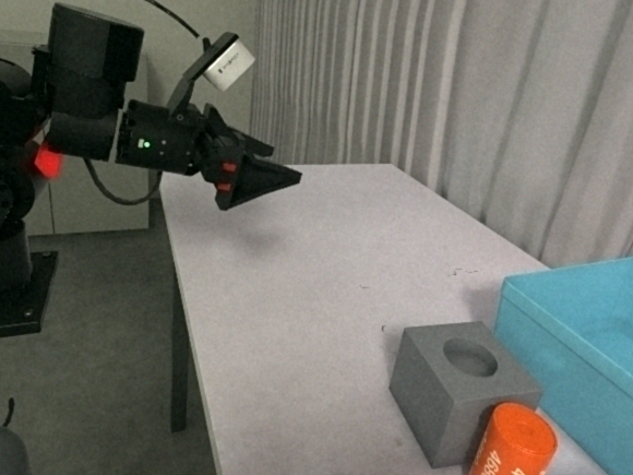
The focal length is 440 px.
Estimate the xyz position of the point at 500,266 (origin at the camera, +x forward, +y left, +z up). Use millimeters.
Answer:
(760, -303, -43)

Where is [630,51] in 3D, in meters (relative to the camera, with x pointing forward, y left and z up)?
(0.617, -0.439, 0.264)

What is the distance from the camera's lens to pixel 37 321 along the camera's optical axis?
1.196ft

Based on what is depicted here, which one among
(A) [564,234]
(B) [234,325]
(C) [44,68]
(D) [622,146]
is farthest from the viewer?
(A) [564,234]

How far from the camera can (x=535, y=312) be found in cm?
47.7

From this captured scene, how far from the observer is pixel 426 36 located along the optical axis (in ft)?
3.342

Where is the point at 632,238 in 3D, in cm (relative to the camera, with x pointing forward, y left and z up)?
(66.1, -45.1, 0.4)

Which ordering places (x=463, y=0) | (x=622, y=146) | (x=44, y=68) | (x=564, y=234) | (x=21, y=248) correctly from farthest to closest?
(x=463, y=0)
(x=564, y=234)
(x=622, y=146)
(x=21, y=248)
(x=44, y=68)

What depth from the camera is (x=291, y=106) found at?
184.3 centimetres

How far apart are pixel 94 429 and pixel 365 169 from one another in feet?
3.279

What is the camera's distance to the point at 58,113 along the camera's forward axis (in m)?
0.319

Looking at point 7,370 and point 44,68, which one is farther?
point 7,370

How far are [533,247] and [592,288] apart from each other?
0.221 metres

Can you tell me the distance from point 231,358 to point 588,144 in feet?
2.007

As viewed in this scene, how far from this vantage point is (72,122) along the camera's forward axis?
1.064 feet

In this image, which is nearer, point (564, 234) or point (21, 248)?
point (21, 248)

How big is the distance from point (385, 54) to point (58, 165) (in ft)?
3.323

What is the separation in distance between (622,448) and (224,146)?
0.427 meters

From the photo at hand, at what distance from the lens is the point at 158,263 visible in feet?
6.373

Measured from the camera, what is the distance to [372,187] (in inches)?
39.68

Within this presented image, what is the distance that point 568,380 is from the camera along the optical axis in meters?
0.458

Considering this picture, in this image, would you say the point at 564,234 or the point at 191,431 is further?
the point at 191,431

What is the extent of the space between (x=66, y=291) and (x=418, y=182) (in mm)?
1400
